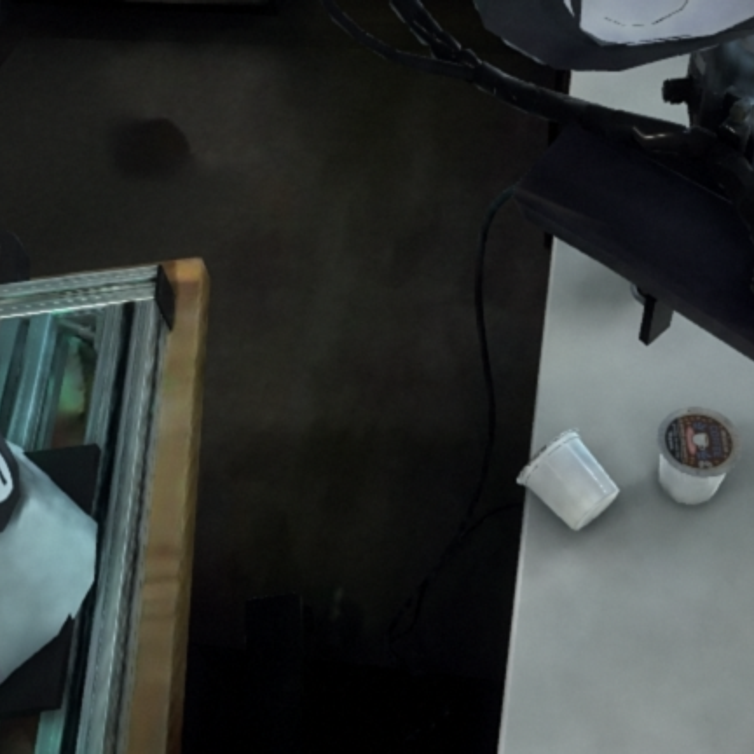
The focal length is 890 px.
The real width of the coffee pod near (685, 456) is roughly 0.048 m.
